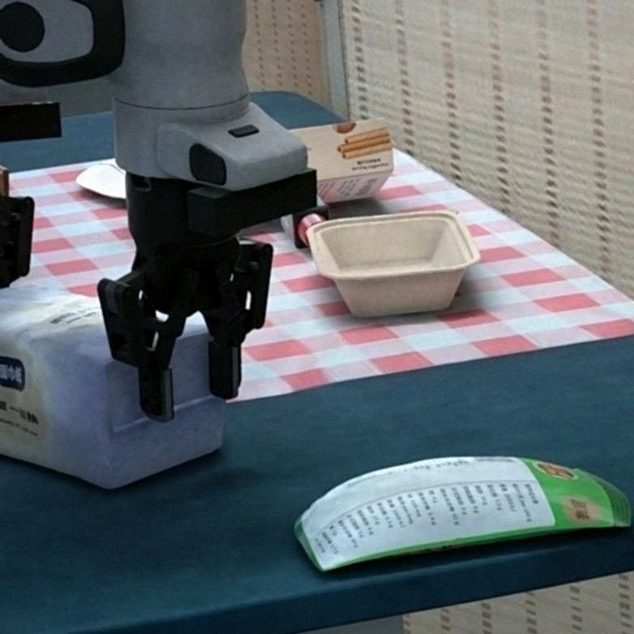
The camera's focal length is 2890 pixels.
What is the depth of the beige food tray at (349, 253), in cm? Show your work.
True size ≈ 12.9 cm
Edges: (317, 271), (480, 256)
Size in the image = √((480 − 317)² + (271 − 256)²) = 164 px
Distance = focal length × true size / size in the image = 2890 × 12.9 / 164 = 227.3 cm
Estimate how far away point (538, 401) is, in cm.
206.6
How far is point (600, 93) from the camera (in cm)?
275.7
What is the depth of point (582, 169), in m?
2.80
